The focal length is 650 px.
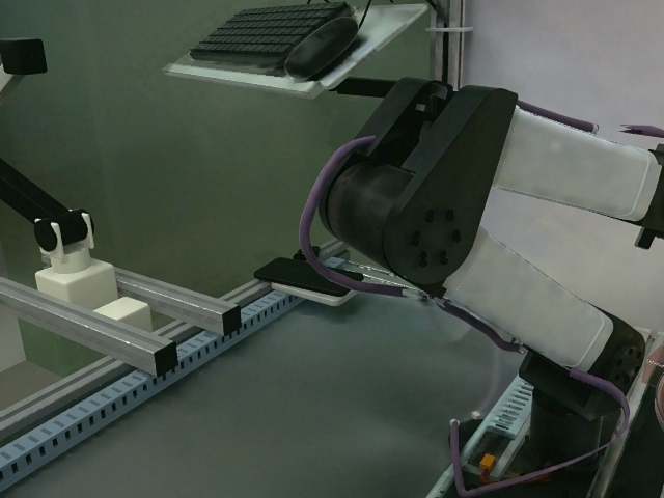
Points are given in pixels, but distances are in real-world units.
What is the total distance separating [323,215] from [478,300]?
0.122m

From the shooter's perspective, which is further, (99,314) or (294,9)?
(294,9)

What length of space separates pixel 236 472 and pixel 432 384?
250 mm

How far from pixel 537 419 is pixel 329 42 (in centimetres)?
47.1

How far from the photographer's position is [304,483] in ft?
1.944

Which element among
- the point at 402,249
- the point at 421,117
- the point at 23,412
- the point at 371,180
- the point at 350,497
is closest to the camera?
the point at 402,249

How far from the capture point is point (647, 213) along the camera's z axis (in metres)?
0.498

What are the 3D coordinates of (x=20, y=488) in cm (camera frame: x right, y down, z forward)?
(-28.8, 22.1, 59.7)

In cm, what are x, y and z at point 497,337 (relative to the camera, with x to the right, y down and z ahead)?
(12.6, 6.8, 49.2)

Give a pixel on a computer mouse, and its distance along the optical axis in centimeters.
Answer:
(340,34), 75.8 centimeters

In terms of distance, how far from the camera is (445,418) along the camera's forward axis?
2.229 ft

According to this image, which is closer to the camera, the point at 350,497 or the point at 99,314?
the point at 350,497

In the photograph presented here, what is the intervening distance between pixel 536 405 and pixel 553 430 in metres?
0.024

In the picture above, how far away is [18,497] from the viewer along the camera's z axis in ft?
1.921

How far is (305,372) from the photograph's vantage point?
0.770 meters

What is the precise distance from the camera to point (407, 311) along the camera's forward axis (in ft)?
2.998

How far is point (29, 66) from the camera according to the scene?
0.759 meters

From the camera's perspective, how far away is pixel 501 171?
1.347 ft
